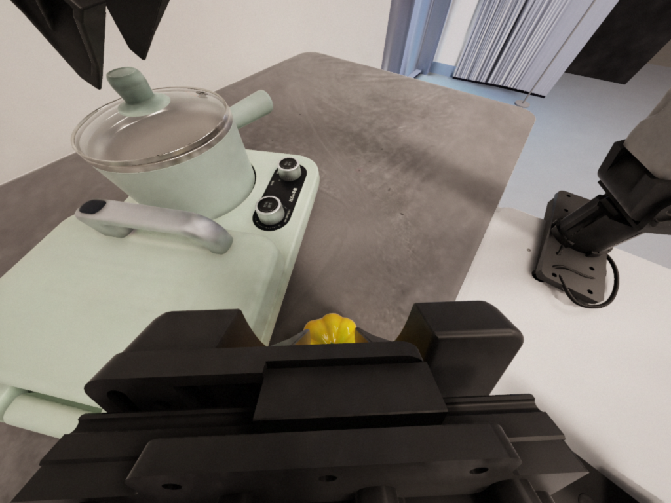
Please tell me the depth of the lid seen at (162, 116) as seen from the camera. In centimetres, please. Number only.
20.4

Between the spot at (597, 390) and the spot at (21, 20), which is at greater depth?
spot at (21, 20)

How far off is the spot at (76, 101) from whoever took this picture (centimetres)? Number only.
40.7

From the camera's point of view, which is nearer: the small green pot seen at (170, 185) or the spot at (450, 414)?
spot at (450, 414)

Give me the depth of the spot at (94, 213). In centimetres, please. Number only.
18.1

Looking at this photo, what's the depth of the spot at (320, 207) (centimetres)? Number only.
35.4

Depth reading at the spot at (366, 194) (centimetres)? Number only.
37.1

